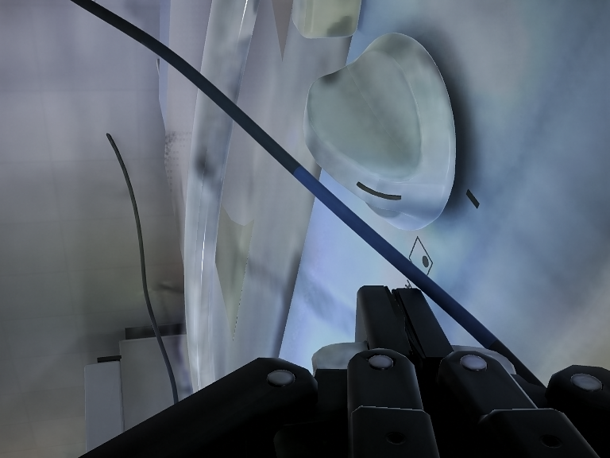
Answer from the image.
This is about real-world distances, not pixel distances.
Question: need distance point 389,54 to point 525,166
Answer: Roughly 4.9 cm

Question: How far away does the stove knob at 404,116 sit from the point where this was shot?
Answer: Roughly 18.0 cm

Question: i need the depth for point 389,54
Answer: Roughly 18.3 cm

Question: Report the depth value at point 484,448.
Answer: Roughly 10.1 cm

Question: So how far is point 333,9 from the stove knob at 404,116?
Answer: Roughly 5.4 cm

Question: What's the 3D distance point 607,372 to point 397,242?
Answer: Roughly 10.5 cm

